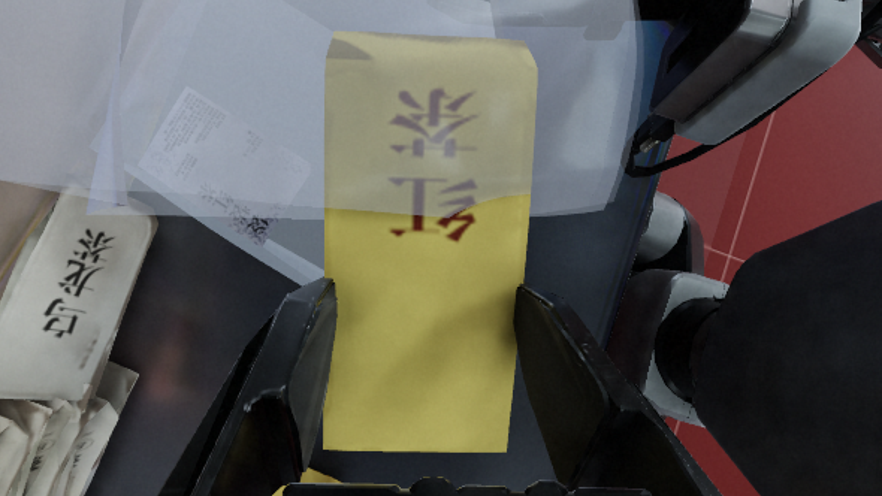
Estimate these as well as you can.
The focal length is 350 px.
> Going 0.04m along the direction the fingers point: short of the single beige sachet near (20, 356) still? Return a boolean.
true
> Would the beige sachet near (90, 423) remain out ahead of the end effector after it moves 0.04m forward? Return a boolean.
true
> For the beige sachet near (90, 423), what's the left/right correction for the gripper?
0.216m to the left
> For the next grasp on the single beige sachet near (20, 356), shift left or shift right?
left
